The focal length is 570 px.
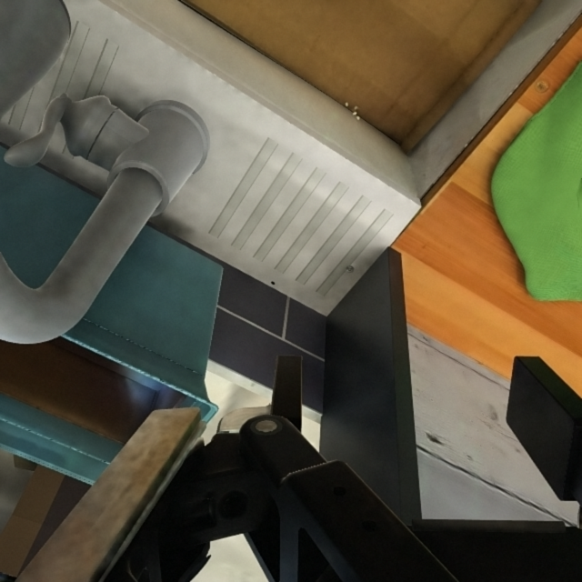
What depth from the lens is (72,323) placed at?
0.217 metres

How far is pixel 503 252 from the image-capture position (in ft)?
1.303

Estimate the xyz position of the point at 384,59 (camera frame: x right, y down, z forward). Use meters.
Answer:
(0.069, -0.171, 0.419)

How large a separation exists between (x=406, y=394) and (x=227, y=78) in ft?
0.706

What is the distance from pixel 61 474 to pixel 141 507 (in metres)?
1.577

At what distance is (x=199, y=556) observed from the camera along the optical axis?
0.114 metres

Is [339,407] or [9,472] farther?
[9,472]

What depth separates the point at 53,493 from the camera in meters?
1.443

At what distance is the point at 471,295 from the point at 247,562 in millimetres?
1645

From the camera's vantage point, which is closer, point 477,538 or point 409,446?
point 477,538

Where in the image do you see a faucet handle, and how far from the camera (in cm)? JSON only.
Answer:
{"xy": [83, 125], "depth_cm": 30.1}

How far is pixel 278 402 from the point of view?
0.437 feet

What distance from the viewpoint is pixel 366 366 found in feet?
1.120

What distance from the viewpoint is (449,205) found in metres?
0.379

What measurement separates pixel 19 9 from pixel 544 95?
0.919 ft

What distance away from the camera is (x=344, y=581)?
80 millimetres

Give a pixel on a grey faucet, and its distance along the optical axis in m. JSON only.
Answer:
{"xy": [109, 232], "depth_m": 0.254}

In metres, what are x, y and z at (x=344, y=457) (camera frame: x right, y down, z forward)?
(0.029, 0.092, 0.311)

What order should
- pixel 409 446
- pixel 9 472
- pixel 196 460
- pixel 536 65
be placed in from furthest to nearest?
pixel 9 472 > pixel 536 65 > pixel 409 446 > pixel 196 460
